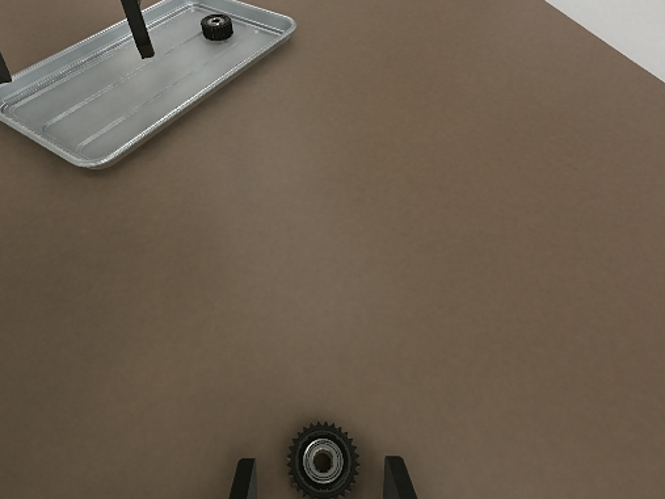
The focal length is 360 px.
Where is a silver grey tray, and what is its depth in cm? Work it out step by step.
Location: (105, 78)
Edge pixels: (28, 137), (276, 13)
Size in pixels = sqrt((276 - 28)^2 + (137 - 13)^2) = 277 px
Real size ≈ 24.1 cm
Depth = focal length * real size / size in pixels = 360 * 24.1 / 277 = 31.3 cm
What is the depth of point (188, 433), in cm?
15.7
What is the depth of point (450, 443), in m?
0.154
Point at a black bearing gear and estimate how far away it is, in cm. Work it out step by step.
Location: (312, 436)
Edge pixels: (288, 462), (358, 462)
Size in pixels = 358 - 288 = 70 px
Real size ≈ 2.7 cm
Depth = focal length * real size / size in pixels = 360 * 2.7 / 70 = 13.9 cm
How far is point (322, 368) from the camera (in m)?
0.172
